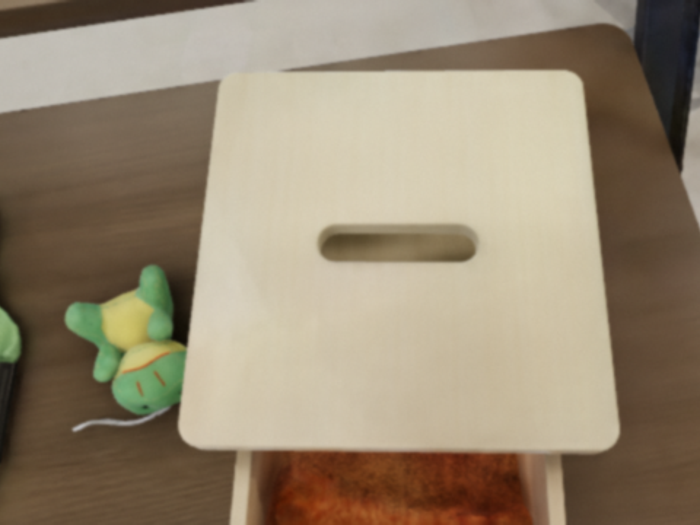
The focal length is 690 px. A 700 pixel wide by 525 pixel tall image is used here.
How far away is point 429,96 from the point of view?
0.28 m

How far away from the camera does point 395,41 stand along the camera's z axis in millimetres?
1291

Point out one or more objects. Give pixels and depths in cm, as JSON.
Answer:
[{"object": "green doll", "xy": [118, 333], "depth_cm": 34.1}, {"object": "wooden box", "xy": [474, 279], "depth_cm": 24.7}]

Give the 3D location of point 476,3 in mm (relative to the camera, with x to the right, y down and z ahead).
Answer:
(241, -494, 1312)

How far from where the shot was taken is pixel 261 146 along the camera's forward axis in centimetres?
27.4

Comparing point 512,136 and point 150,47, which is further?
point 150,47

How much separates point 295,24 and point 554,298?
1188 mm

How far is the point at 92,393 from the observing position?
0.36 m

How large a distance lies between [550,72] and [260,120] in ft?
0.39

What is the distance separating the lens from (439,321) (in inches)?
9.54

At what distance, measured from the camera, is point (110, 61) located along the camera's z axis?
4.318 ft

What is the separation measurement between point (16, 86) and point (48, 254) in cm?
107.2

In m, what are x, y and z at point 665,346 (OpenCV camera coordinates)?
(0.159, 0.042, 0.342)

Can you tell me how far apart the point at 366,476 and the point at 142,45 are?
1227 millimetres

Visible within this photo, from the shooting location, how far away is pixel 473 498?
268 millimetres

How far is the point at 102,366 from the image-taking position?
1.082 ft

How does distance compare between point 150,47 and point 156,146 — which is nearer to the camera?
point 156,146

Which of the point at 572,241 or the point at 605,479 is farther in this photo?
the point at 605,479
